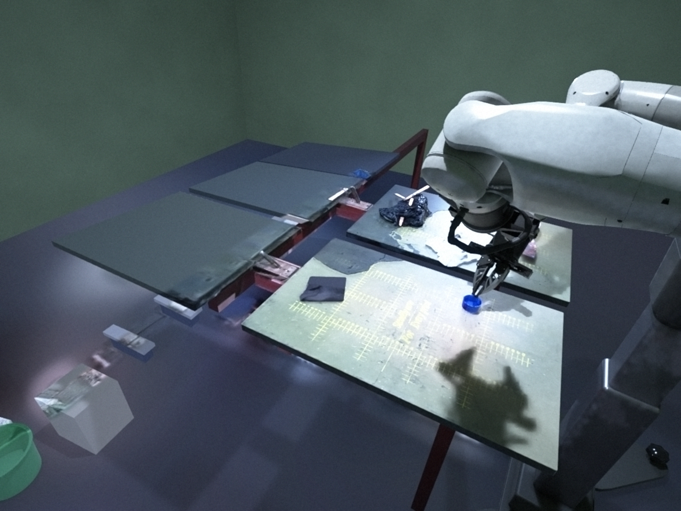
How much distance separates the camera from the dark flat sheet at (316, 284)? (in centimetres) Number only.
89.7

How much distance separates the camera from pixel (601, 480)? (in centimetres) Number only.
126.8

How much distance separates the camera from pixel (611, 429)? (in centimetres) Number only.
92.0

How much distance separates the camera from pixel (518, 272)? (in centimetres) Number only.
81.3

How much distance separates the camera from pixel (420, 501)? (in centimetres) Number only.
116.8

How much distance separates the camera from pixel (495, 246)? (in centimetres) Number only.
50.0

Tell me the distance between pixel (495, 246) and the dark flat sheet at (316, 284). (in centimetres) Number only.
48.3

